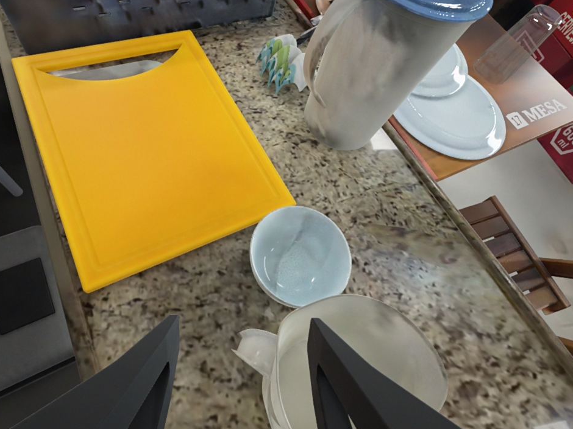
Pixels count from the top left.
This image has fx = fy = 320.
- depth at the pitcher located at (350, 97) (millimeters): 459
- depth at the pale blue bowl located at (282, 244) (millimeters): 447
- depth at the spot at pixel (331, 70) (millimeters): 455
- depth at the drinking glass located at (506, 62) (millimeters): 730
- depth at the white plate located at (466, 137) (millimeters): 644
